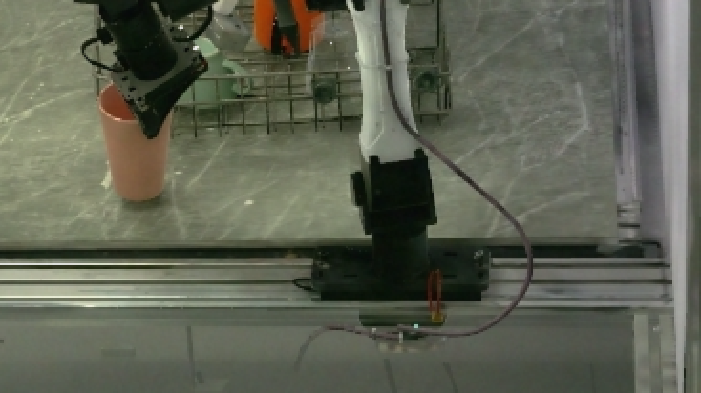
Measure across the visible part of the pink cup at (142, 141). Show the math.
Physical size ≈ 7.3 cm
Edges: (105, 141), (168, 141)
Apparent size = 168 − 105 = 63 px
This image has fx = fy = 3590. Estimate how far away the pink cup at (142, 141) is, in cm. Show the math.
Depth = focal length × physical size ÷ apparent size = 3590 × 7.3 ÷ 63 = 416.0 cm
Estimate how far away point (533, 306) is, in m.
4.020
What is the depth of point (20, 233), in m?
4.217
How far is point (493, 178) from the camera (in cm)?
422.7
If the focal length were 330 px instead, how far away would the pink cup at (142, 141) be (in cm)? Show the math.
Depth = focal length × physical size ÷ apparent size = 330 × 7.3 ÷ 63 = 38.2 cm
